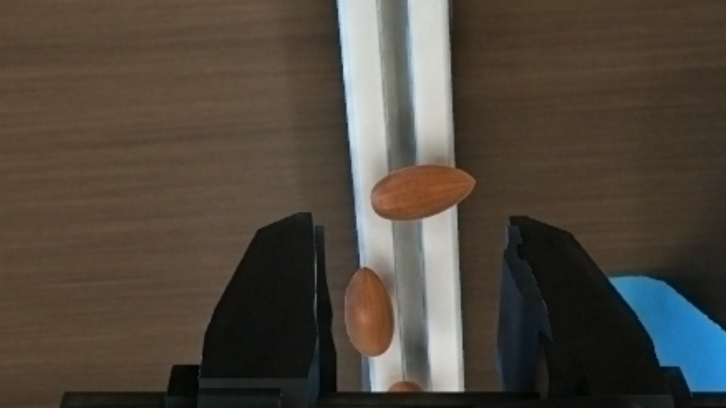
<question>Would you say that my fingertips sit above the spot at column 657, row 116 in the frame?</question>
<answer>No.</answer>
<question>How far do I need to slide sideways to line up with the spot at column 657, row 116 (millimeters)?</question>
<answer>Right: 54mm.</answer>
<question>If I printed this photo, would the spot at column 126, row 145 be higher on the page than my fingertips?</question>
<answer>Yes.</answer>
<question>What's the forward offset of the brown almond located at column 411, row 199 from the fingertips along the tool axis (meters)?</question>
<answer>0.024m.</answer>
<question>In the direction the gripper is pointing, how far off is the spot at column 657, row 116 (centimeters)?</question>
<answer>5.2cm.</answer>
